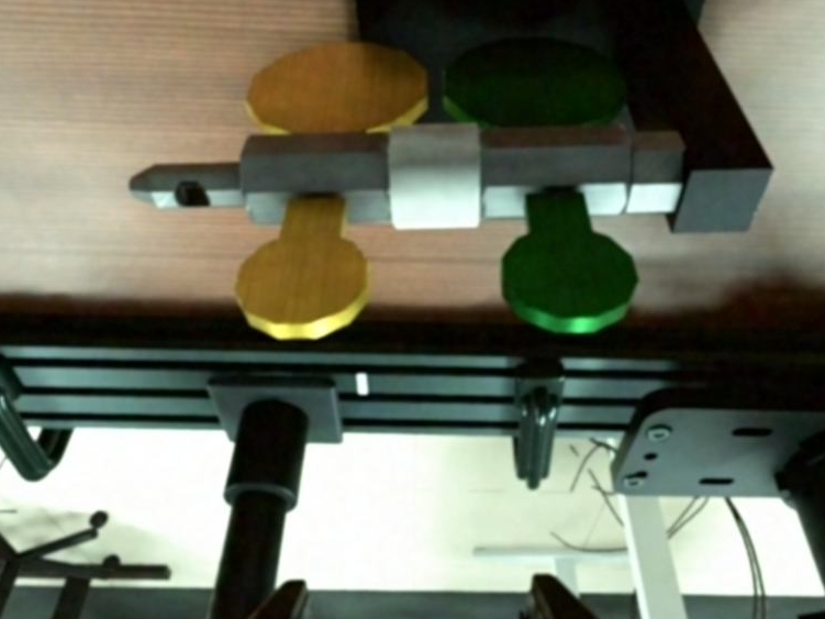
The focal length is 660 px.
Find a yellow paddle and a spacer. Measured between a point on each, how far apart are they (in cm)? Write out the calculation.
Yellow paddle: pixel (324, 178), depth ≈ 13.3 cm
Spacer: pixel (439, 153), depth ≈ 13.1 cm
Difference in the image plane ≈ 2.4 cm
Depth difference = 13.3 − 13.1 = 0.2 cm
Total distance = √(difference in the image plane² + depth difference²) = √(2.4² + 0.2²) = 2.4 cm
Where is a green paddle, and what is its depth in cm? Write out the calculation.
Position in the image: (546, 132)
Edge pixels: (480, 189), (631, 180)
Span in pixels = √((631 − 480)² + (189 − 180)²) = 151 px
Real span ≈ 3.0 cm
Distance from the camera = focal length × real span ÷ span in pixels = 660 × 3.0 ÷ 151 = 13.1 cm
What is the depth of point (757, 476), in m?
0.292
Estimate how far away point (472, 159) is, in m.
0.131
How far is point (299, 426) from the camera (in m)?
0.287
